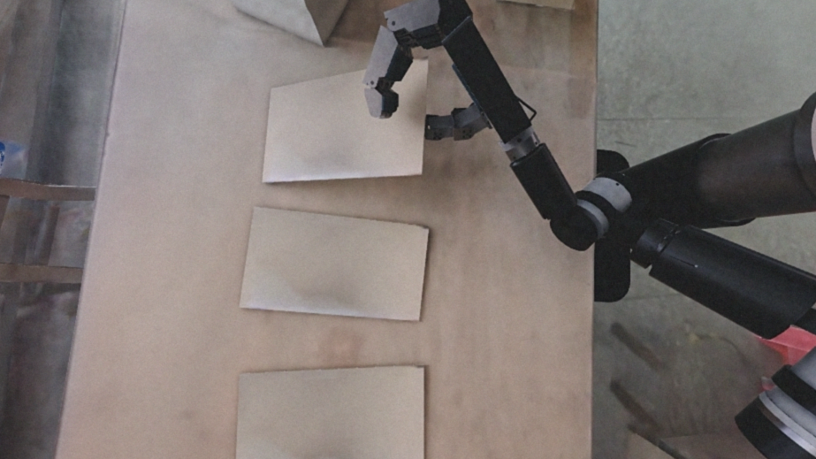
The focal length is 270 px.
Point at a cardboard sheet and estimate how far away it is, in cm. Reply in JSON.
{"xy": [378, 271], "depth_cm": 49.4}
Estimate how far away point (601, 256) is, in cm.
98.3
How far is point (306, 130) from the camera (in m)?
0.461
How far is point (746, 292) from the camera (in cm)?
25.3
